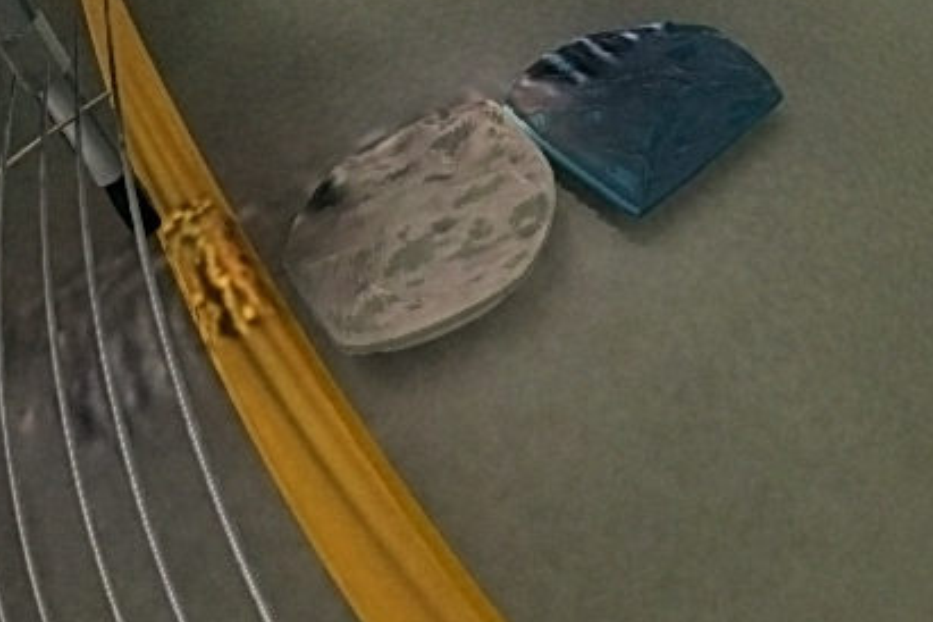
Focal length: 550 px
Prompt: The grey cushion @ column 407, row 223 is how far from the blue slab @ column 648, row 141?
Response: Roughly 14 cm

Prompt: How wide is the grey cushion, for grasping purposes?
Response: Roughly 12 cm

Prompt: I want to know how far the blue slab @ column 648, row 141 is from the camera.
Response: Roughly 26 cm

